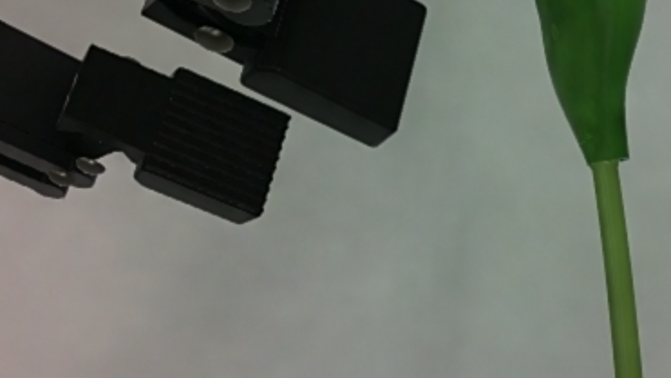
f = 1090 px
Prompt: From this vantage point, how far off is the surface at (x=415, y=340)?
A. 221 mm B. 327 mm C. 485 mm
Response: B

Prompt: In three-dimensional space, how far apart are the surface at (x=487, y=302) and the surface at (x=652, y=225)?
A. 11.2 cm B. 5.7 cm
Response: B

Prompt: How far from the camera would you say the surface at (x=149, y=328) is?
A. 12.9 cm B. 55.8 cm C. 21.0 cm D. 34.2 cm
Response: D

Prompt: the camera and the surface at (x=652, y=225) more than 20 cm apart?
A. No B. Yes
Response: B

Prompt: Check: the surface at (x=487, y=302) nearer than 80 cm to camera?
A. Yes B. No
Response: A

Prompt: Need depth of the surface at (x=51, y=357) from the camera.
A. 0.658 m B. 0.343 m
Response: B

